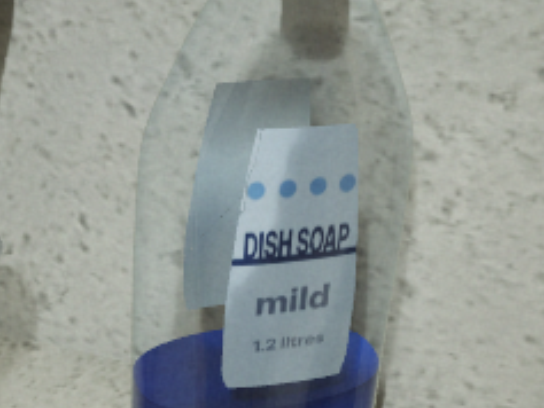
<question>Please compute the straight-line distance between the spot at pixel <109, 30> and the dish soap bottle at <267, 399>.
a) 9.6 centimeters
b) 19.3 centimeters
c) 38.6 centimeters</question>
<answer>b)</answer>
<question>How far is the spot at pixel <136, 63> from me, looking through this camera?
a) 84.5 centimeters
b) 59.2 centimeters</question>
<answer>b)</answer>
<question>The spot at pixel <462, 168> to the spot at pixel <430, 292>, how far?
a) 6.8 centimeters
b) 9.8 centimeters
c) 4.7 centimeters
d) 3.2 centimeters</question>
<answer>a)</answer>
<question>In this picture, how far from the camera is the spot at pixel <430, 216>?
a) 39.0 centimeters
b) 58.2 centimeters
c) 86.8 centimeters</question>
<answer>b)</answer>
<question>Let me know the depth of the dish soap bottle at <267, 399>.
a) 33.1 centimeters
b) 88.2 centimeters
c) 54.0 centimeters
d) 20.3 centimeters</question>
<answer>c)</answer>
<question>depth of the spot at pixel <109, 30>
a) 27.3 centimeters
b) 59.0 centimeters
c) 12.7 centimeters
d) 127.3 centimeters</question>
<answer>b)</answer>
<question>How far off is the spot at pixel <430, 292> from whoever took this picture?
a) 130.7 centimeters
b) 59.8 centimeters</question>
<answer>b)</answer>
